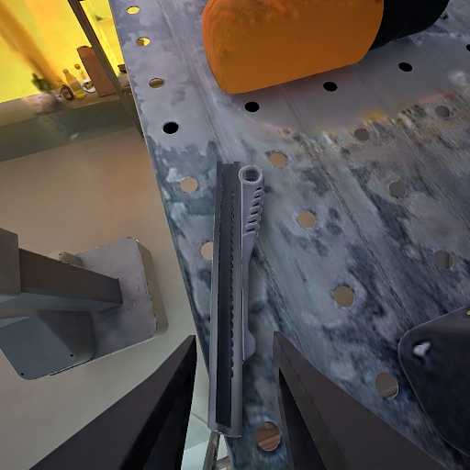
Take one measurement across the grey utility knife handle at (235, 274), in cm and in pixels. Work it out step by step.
True size ≈ 14.8 cm
Opposite edges: (228, 436), (240, 166)
Size in the image = sqrt((240 - 228)^2 + (436 - 166)^2) = 270 px
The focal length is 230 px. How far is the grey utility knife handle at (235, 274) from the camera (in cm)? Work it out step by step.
Depth = focal length * true size / size in the image = 230 * 14.8 / 270 = 12.6 cm
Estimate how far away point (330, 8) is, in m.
0.150
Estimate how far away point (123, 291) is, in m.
1.084
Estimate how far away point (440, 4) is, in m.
0.180
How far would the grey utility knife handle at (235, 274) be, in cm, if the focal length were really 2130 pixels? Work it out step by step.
Depth = focal length * true size / size in the image = 2130 * 14.8 / 270 = 116.8 cm
